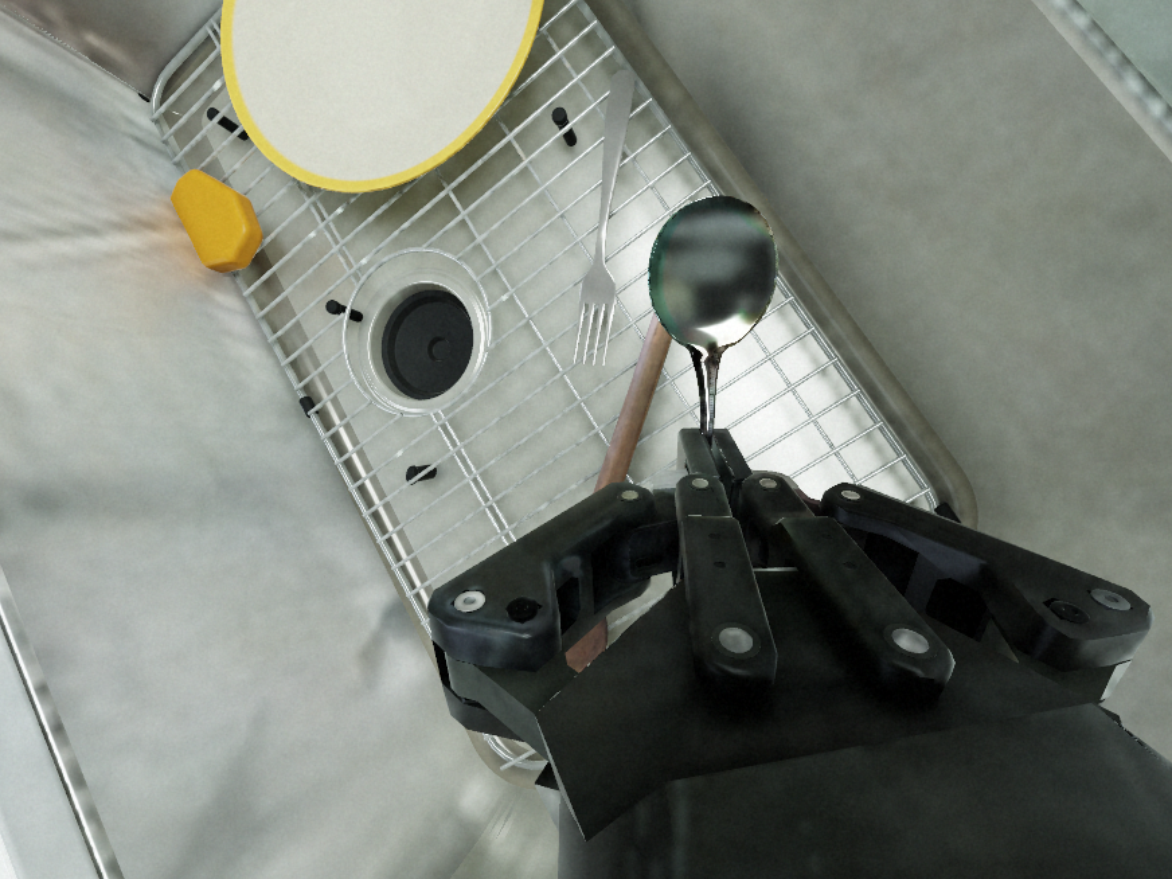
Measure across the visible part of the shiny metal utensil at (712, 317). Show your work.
Real size ≈ 3.5 cm
Opposite edges: (648, 291), (749, 333)
Apparent size = sqrt((749 - 648)^2 + (333 - 291)^2) = 109 px
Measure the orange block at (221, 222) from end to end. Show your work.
Real size ≈ 8.5 cm
Opposite edges: (195, 169), (244, 267)
Apparent size = sqrt((244 - 195)^2 + (267 - 169)^2) = 110 px
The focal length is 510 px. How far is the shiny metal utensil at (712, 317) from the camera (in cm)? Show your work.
Distance = focal length * real size / apparent size = 510 * 3.5 / 109 = 16.4 cm
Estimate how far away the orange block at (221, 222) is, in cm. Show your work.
Distance = focal length * real size / apparent size = 510 * 8.5 / 110 = 39.4 cm
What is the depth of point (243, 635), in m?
0.288
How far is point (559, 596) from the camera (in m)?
0.113
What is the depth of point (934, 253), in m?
0.219
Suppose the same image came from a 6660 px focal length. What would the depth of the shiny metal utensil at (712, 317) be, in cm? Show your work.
Distance = focal length * real size / apparent size = 6660 * 3.5 / 109 = 213.9 cm
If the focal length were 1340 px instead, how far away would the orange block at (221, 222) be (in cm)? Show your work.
Distance = focal length * real size / apparent size = 1340 * 8.5 / 110 = 103.5 cm
